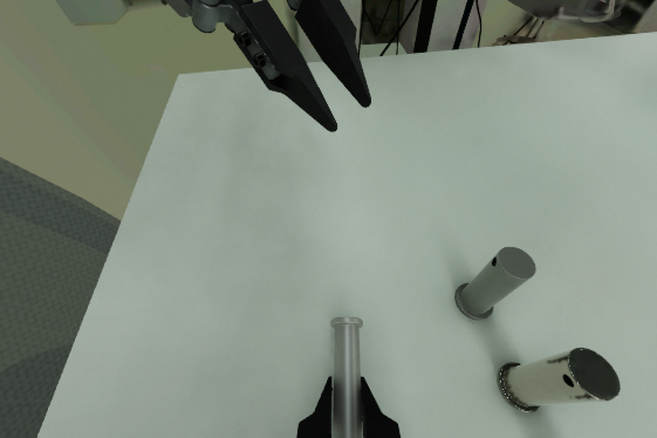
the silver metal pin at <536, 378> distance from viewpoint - 136 mm
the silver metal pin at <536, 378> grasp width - 23 mm
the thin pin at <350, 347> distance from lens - 138 mm
